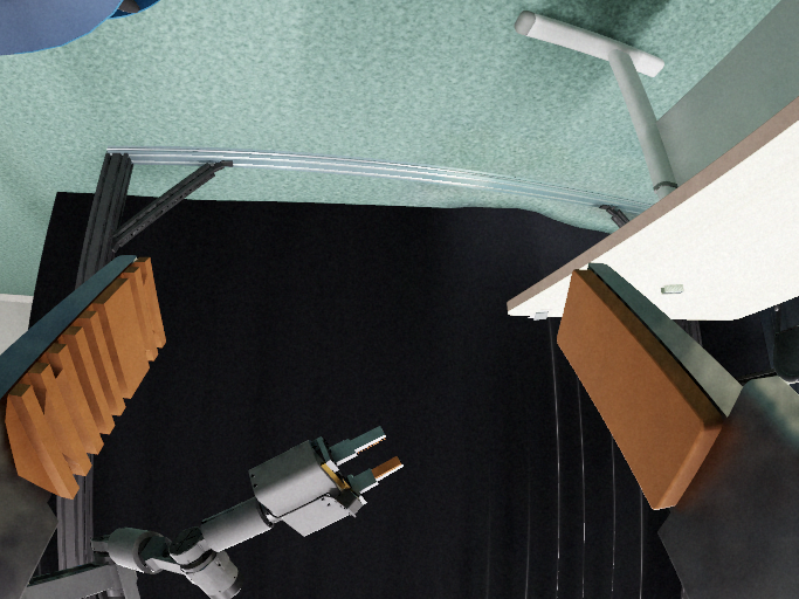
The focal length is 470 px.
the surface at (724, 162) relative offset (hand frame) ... 28.6 centimeters right; 0.2 centimeters up; 22.9 centimeters forward.
